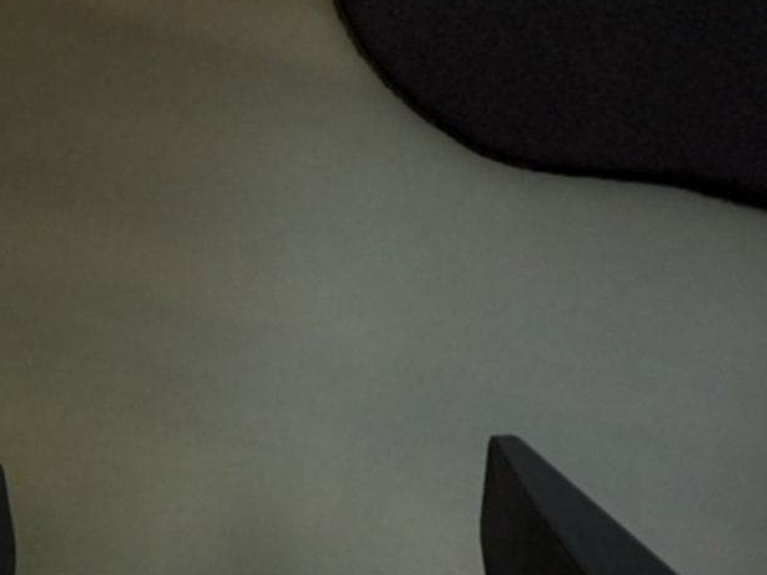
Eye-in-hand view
Out of pixel (x=22, y=325) and the dark sock at (x=701, y=41), the TCP is closer to pixel (x=22, y=325).
